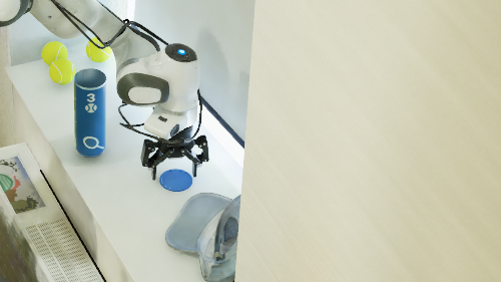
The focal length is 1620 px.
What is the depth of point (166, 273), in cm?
346.1
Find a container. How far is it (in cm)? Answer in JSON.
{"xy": [89, 96], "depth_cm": 360.0}
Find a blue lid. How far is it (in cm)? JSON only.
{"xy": [170, 177], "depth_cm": 368.4}
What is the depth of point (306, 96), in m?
2.42
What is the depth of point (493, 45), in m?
1.89
